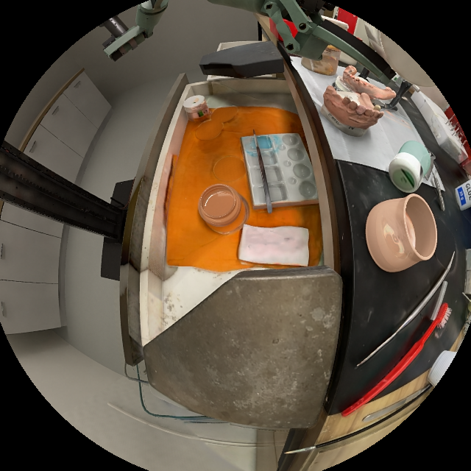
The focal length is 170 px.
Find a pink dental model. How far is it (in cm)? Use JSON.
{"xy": [354, 115], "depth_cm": 10.9}
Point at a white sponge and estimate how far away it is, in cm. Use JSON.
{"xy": [262, 249], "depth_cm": 28.5}
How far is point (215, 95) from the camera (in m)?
0.401
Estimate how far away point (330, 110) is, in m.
0.128
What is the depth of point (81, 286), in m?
1.093
